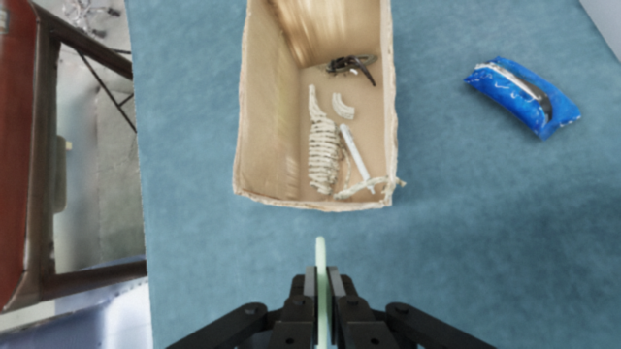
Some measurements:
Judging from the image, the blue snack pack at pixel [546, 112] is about 117 mm long.
